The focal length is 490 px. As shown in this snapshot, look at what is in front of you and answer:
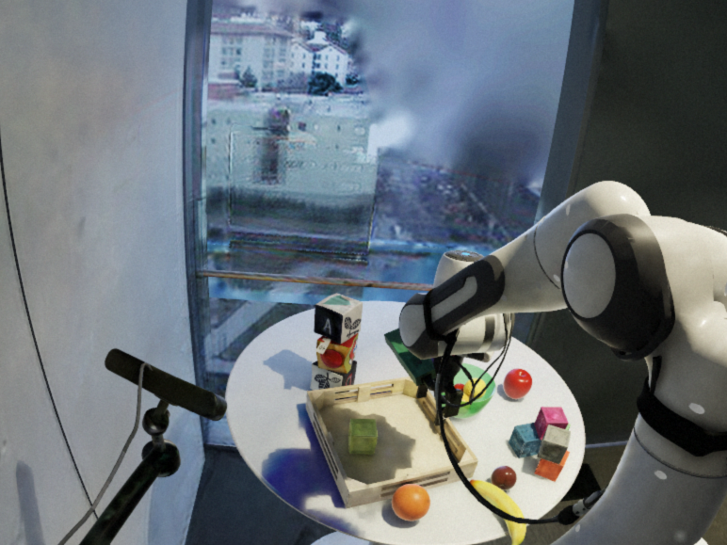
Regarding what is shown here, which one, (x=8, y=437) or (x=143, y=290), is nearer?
(x=8, y=437)

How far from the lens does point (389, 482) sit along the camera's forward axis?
872 mm

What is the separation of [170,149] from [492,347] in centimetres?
116.0

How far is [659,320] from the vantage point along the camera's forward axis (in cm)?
32.5

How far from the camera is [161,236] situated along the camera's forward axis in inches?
55.91

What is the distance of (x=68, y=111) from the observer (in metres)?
0.761

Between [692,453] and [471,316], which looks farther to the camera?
[471,316]

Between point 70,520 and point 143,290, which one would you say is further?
point 143,290

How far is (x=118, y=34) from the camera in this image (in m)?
0.906

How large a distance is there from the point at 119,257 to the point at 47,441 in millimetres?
495

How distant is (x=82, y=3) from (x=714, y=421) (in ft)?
3.555

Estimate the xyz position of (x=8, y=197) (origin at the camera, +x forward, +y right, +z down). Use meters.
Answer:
(0.609, -0.540, -0.113)

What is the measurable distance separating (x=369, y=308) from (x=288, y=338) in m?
0.312

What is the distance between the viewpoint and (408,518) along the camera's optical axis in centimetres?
82.2

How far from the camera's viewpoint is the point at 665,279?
32.4 centimetres

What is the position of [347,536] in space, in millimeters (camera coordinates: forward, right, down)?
(1895, -66, 1121)

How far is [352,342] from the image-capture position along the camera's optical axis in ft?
3.631

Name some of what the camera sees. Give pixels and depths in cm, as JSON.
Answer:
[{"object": "green block", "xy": [358, 433], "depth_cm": 97.9}, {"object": "patterned toy block", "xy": [334, 350], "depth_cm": 109.0}, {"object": "orange fruit", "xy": [406, 503], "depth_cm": 82.1}, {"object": "grey block", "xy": [552, 447], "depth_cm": 93.1}]
